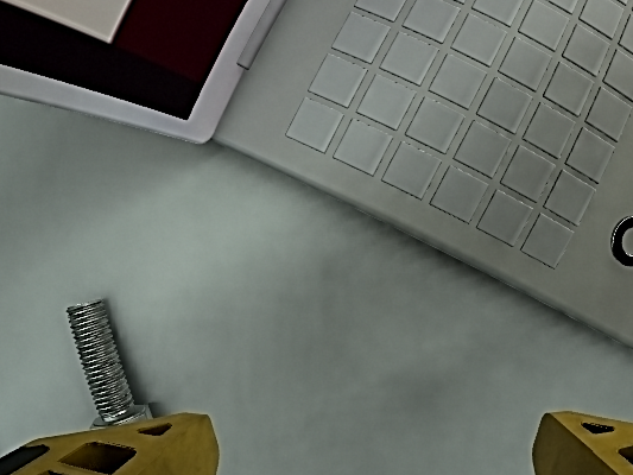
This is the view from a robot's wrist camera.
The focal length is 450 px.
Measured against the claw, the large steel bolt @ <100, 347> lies left.
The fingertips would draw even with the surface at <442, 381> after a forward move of 80 millimetres.
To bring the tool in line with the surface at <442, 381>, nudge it right.
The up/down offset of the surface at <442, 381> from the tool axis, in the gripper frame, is 50 millimetres down.
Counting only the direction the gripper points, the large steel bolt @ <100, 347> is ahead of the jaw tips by 74 millimetres.
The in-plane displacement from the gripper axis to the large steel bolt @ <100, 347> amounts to 121 millimetres left and 38 millimetres down.
